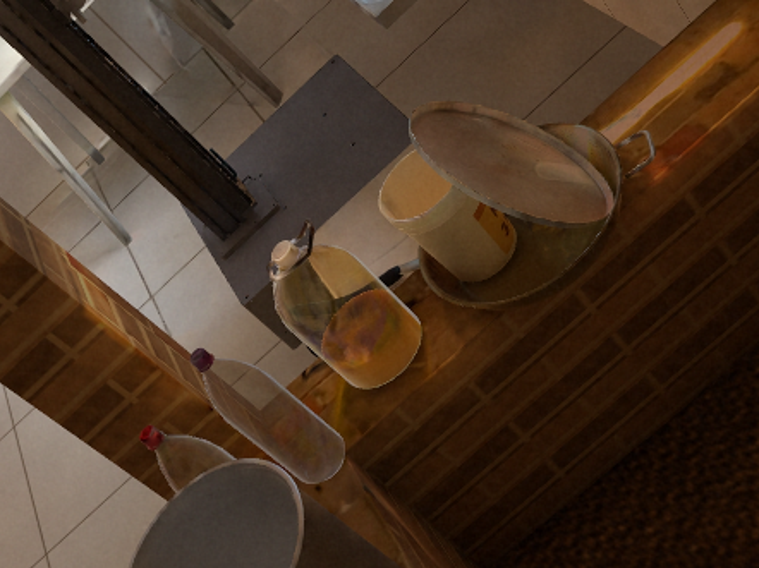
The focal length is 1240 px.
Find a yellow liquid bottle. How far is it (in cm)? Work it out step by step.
Pixel: (390, 335)
Endpoints: (312, 351), (382, 281)
Size in the image = √((382 - 312)² + (351 - 281)²) = 99 px
True size ≈ 16.2 cm
Depth = focal length · true size / size in the image = 1240 · 16.2 / 99 = 202.9 cm
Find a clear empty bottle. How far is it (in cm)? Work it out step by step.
Pixel: (321, 448)
Endpoints: (252, 441), (291, 393)
Size in the image = √((291 - 252)² + (441 - 393)²) = 62 px
True size ≈ 9.8 cm
Depth = focal length · true size / size in the image = 1240 · 9.8 / 62 = 196.0 cm
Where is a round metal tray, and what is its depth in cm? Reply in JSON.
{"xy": [481, 158], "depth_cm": 197.0}
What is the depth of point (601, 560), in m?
2.19
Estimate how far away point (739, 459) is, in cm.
212.3
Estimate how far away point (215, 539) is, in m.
1.86
